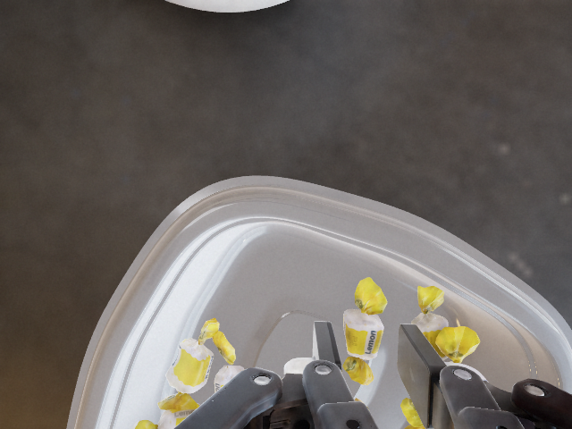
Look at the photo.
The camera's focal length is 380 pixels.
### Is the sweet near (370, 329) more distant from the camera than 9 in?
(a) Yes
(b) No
b

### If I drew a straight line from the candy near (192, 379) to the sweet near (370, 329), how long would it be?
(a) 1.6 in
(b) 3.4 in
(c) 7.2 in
b

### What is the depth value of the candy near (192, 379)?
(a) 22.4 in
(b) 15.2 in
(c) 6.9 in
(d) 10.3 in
c

